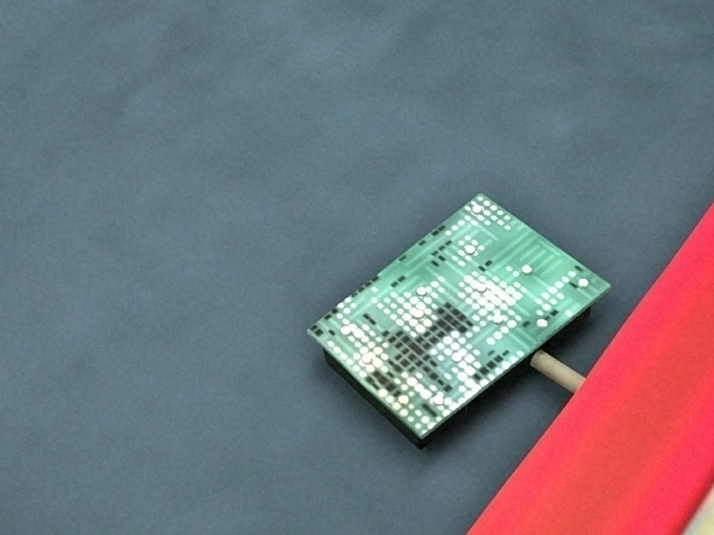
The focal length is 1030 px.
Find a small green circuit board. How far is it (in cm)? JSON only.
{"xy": [488, 309], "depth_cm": 21.4}
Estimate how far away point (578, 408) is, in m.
0.196
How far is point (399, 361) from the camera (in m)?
0.210
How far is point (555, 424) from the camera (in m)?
0.194
